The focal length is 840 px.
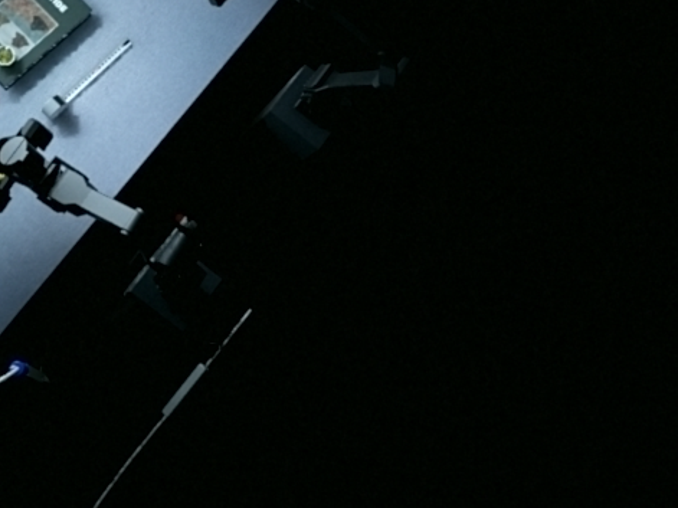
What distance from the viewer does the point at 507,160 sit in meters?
2.86

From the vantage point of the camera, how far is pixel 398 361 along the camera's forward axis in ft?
8.80

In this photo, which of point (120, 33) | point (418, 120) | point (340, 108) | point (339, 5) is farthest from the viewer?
point (418, 120)

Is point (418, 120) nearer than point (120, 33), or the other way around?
point (120, 33)

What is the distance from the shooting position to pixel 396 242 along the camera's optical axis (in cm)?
271.3

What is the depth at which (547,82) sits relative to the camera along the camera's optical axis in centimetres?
293.5

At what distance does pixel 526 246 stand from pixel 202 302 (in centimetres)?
141.9

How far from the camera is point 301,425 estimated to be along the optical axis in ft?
8.43

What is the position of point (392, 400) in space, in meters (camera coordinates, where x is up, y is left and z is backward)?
(-0.444, -0.154, -2.666)

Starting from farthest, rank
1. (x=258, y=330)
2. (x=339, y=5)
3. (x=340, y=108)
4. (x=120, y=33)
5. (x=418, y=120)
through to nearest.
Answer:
1. (x=418, y=120)
2. (x=258, y=330)
3. (x=340, y=108)
4. (x=120, y=33)
5. (x=339, y=5)

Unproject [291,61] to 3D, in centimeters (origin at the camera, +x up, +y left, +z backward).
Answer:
(61.6, 15.0, -264.9)

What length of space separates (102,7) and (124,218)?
0.63 metres

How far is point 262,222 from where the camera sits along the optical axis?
2.58 meters

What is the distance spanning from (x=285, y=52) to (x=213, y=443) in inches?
48.25

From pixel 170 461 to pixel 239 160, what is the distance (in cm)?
89.4

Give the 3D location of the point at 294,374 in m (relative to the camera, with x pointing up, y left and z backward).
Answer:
(-0.361, 0.139, -2.573)

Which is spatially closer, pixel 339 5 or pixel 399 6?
pixel 339 5

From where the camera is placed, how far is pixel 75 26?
169.7 centimetres

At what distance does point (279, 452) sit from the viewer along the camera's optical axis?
2.54 metres

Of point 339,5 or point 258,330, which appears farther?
point 258,330

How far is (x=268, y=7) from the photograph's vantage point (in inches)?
72.73

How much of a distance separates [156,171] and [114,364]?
0.58 m

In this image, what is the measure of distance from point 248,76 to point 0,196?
49.05 inches
